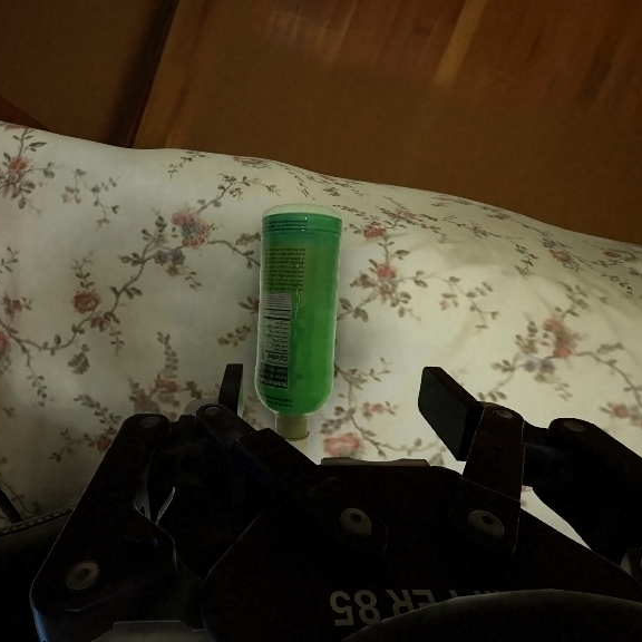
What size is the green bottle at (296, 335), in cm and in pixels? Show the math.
Actual size ≈ 18.8 cm
Opposite edges: (293, 439), (302, 203)
Size in pixels = √((302 − 293)² + (439 − 203)²) = 236 px
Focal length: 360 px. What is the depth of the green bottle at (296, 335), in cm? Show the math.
Depth = focal length × actual size / size in pixels = 360 × 18.8 / 236 = 28.7 cm
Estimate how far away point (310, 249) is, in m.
0.268
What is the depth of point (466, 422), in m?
0.127
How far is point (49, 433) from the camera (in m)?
0.354
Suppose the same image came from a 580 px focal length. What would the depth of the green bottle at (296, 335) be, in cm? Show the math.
Depth = focal length × actual size / size in pixels = 580 × 18.8 / 236 = 46.2 cm
